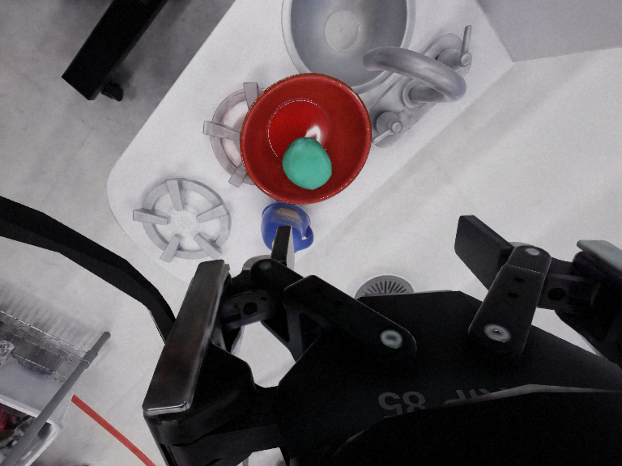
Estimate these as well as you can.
When you look at this picture and think about how far things are from the camera, which would you say is nearer, the toy tap knob @ (465, 60) or the faucet spout @ (440, 74)?
[1] the toy tap knob
[2] the faucet spout
2
Which is farther out, the spot at pixel (245, 264) or the spot at pixel (510, 295)?
[1] the spot at pixel (510, 295)
[2] the spot at pixel (245, 264)
2
Q: distance between the green ball @ (296, 158) and the toy tap knob @ (465, 60)?
[1] 89 mm
[2] 215 mm
[3] 139 mm
2
Does the green ball @ (296, 158) lie beyond 180 mm of the camera?
[1] No
[2] Yes
2
I'd like to know the distance between the spot at pixel (13, 160) and the faucet spout @ (440, 74).
[1] 1108 mm
[2] 569 mm
1
What is the depth value of the spot at pixel (440, 117)?
[1] 785 mm
[2] 1461 mm
[3] 422 mm
[4] 227 mm
3
